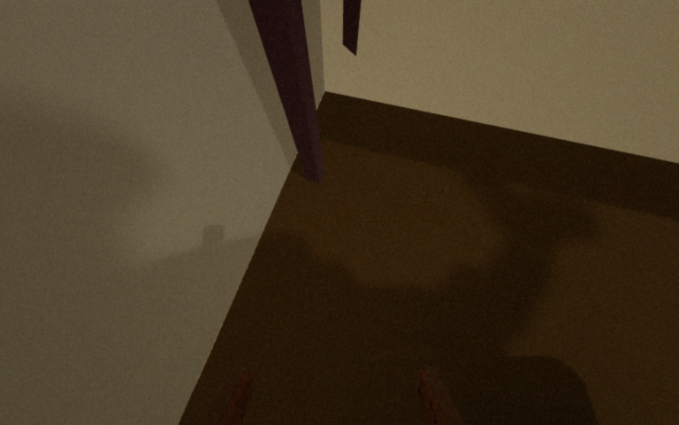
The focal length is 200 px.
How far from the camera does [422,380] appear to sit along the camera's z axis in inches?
3.28

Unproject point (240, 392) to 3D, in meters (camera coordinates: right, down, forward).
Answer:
(-0.038, 0.070, 0.077)

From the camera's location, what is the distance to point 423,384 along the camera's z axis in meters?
0.083

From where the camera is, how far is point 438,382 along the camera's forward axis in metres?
0.080

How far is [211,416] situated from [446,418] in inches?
3.23

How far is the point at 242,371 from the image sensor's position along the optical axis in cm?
8.5

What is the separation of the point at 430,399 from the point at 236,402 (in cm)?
7.3

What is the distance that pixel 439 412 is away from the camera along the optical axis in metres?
0.071

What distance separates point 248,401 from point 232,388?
0.47 inches

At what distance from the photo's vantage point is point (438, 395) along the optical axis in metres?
0.076

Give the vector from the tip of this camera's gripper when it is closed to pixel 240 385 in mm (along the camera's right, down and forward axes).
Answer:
(-38, -4, -8)

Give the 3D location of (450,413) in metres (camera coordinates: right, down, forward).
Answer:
(0.039, 0.071, 0.070)

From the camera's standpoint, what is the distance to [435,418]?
71mm

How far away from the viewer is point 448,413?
0.070 meters

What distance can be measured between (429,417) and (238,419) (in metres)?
0.073

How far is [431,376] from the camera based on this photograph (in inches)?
3.25

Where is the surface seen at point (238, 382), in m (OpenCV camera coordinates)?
(-0.041, 0.069, 0.081)

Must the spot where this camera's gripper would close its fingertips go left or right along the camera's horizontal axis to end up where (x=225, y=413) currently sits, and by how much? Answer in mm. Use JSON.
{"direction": "left", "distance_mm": 38}

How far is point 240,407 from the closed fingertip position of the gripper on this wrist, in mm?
38
